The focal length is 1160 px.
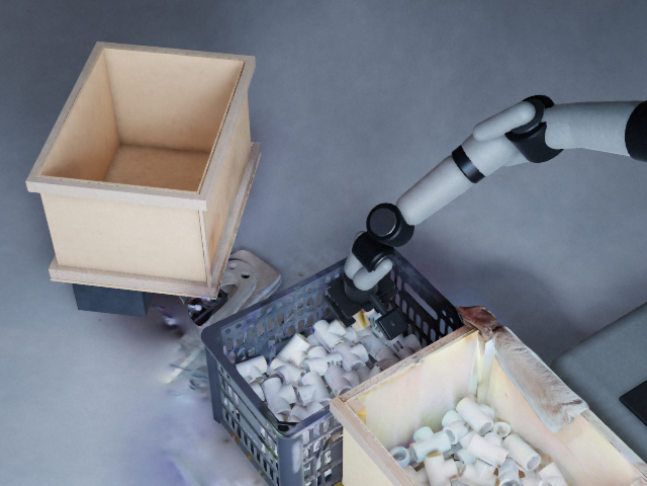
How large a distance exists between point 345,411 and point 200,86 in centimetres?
81.5

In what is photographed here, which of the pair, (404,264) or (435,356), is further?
(404,264)

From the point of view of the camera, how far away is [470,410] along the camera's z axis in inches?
76.44

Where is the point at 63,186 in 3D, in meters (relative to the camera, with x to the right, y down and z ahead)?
(-0.443, -0.096, 1.979)

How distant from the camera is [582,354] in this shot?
6.209 feet

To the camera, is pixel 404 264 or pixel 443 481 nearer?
pixel 443 481

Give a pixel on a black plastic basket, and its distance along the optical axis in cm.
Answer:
[293,463], 182.1 cm

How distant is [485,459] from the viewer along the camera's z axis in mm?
1892

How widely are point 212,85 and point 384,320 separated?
0.64m

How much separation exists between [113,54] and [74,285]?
17.93 inches

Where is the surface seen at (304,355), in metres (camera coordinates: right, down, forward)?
(-0.033, 0.197, 2.024)

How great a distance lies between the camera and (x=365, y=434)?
172.8 centimetres

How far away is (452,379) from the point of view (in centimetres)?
192.1

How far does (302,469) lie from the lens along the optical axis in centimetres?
185.5

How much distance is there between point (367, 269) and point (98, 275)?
54.0cm

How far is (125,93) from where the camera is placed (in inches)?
91.53

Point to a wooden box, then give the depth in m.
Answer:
[171,174], 2.354 m

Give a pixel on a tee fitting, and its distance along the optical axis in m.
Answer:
(282, 401), 1.938 m

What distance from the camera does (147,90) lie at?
231.0 cm
